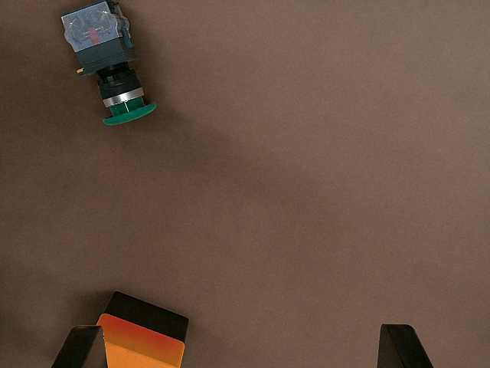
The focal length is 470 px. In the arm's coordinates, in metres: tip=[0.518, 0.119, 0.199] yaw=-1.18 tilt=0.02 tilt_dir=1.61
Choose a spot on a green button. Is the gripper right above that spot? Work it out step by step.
Green button: pixel (102, 40)
Spot straight below the gripper: (251, 130)
Offset right in the picture ≈ -0.098 m
Offset up in the picture ≈ 0.066 m
Picture right, in the arm's axes = (cos(yaw), sin(yaw)) = (cos(-1.18), sin(-1.18)) = (0.381, -0.925)
Picture up, in the arm's axes = (-sin(yaw), cos(yaw)) = (0.925, 0.381)
Move = offset right × picture right + offset up × picture up = -0.098 × (0.381, -0.925) + 0.066 × (0.925, 0.381) = (0.024, 0.116) m
New position = tip + move = (0.518, 0.119) + (0.024, 0.116) = (0.542, 0.235) m
Distance to move = √(0.024² + 0.116²) = 0.118 m
Lined up (within 0.02 m)? 0.118 ≥ 0.02, so no
